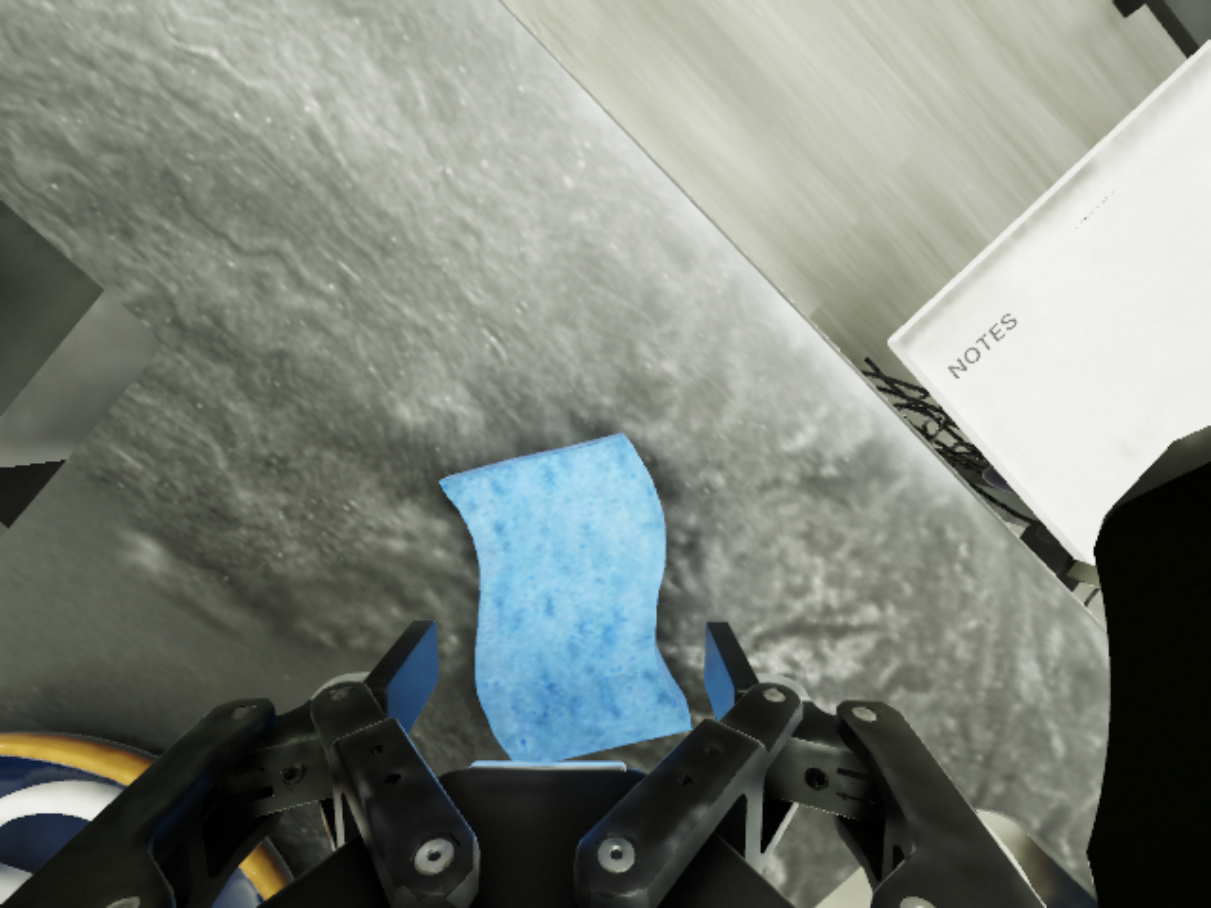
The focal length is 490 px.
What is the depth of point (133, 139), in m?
0.177
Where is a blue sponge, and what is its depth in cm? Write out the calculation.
Pixel: (562, 570)
Endpoints: (542, 452), (596, 750)
Size in the image = √((596 − 542)² + (750 − 452)²) = 303 px
Physical size ≈ 11.4 cm
Distance from the camera = focal length × physical size ÷ size in the image = 490 × 11.4 ÷ 303 = 18.4 cm
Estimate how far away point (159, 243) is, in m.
0.182
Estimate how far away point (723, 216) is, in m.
1.008
